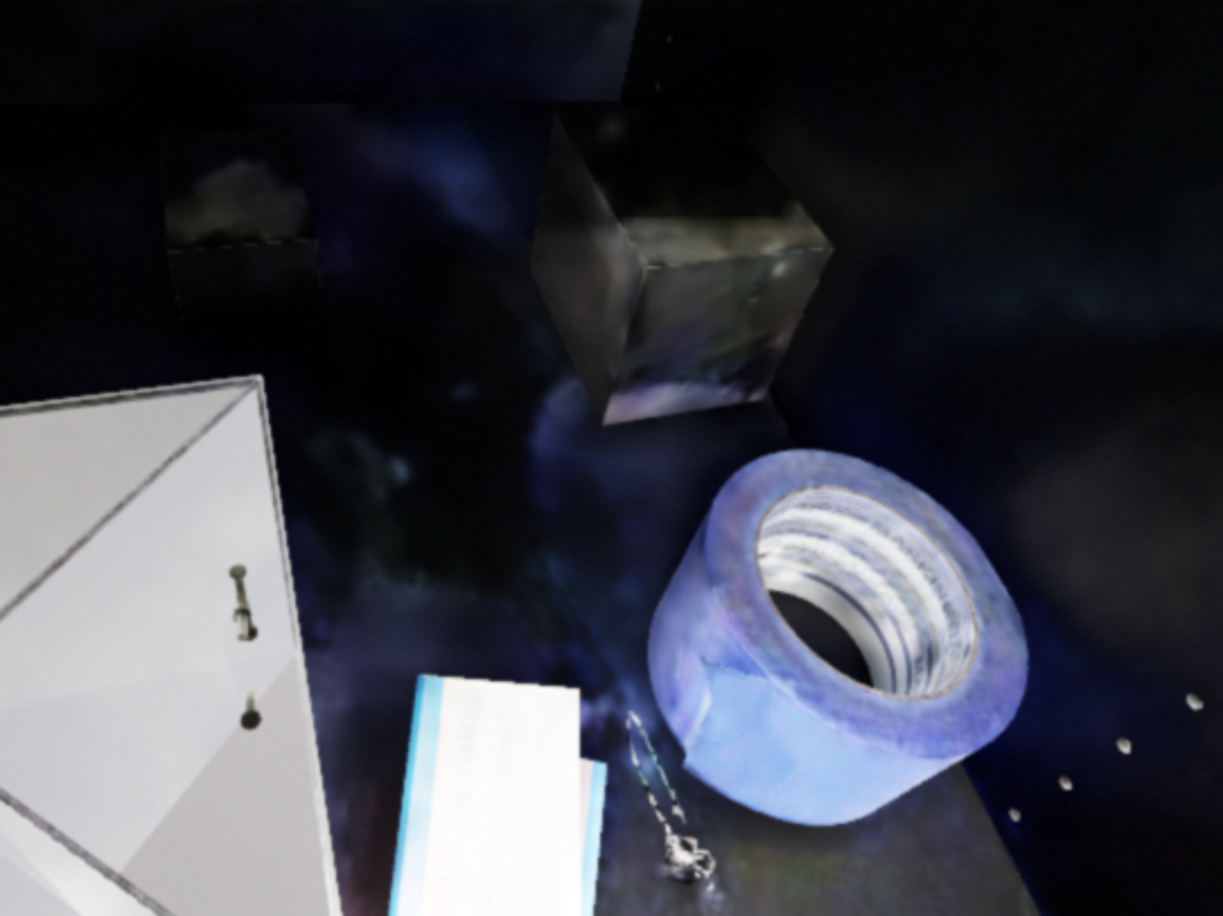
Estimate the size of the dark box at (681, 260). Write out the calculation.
Physical span ≈ 15.4 cm
Edges: (672, 103), (690, 410)
Apparent span = sqrt((690 - 672)^2 + (410 - 103)^2) = 308 px
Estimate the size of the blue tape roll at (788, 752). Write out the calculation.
Physical span ≈ 13.0 cm
Edges: (756, 809), (924, 492)
Apparent span = sqrt((924 - 756)^2 + (809 - 492)^2) = 359 px
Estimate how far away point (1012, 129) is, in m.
0.301
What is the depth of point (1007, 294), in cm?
30.9
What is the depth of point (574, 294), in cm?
45.3
